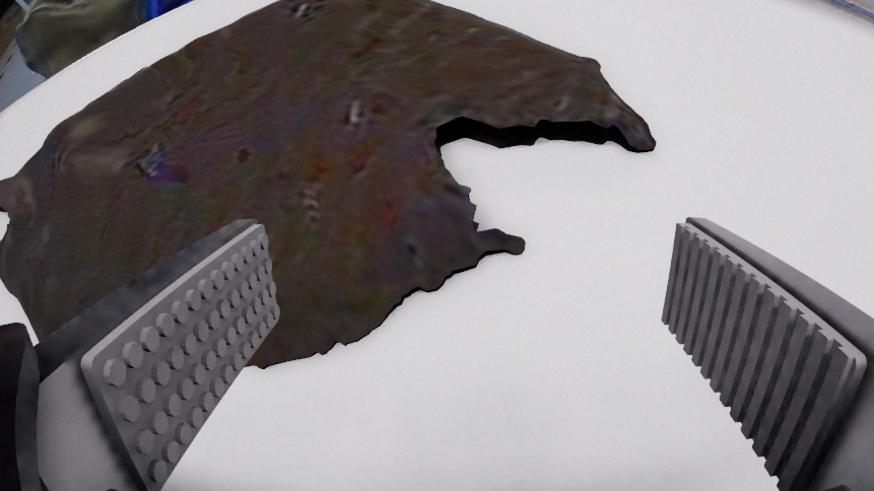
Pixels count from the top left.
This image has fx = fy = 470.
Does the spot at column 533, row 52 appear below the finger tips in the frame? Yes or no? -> no
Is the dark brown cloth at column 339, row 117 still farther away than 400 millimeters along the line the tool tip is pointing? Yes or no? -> no
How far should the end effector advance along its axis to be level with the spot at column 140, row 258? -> 108 millimeters
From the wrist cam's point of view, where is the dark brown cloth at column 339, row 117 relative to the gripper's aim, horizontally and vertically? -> left 66 millimeters and up 25 millimeters
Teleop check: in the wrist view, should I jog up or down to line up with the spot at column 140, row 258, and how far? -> down 39 millimeters
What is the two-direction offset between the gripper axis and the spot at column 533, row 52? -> right 35 millimeters and up 60 millimeters
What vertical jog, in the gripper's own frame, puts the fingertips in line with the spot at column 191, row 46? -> up 86 millimeters
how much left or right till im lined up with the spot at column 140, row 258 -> left 180 millimeters
